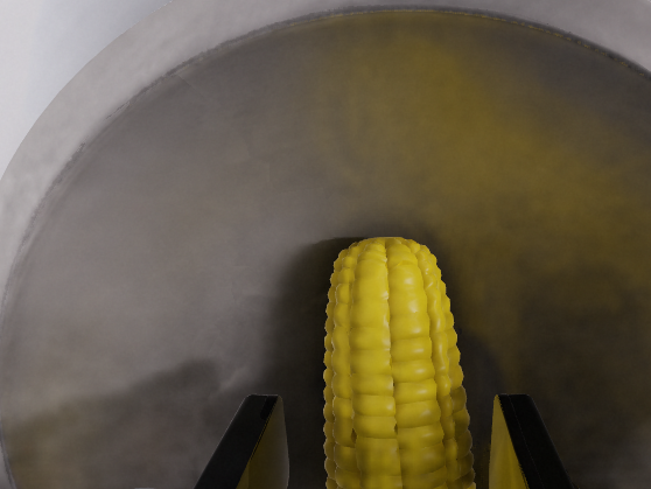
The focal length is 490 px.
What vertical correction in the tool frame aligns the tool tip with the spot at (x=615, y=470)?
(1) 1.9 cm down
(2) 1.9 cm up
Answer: 1
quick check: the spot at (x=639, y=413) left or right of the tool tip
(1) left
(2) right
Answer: 2
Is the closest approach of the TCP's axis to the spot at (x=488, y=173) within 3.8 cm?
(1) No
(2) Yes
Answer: 1
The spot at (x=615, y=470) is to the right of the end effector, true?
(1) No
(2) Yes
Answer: 2
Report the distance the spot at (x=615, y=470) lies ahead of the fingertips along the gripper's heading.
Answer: 0.6 cm
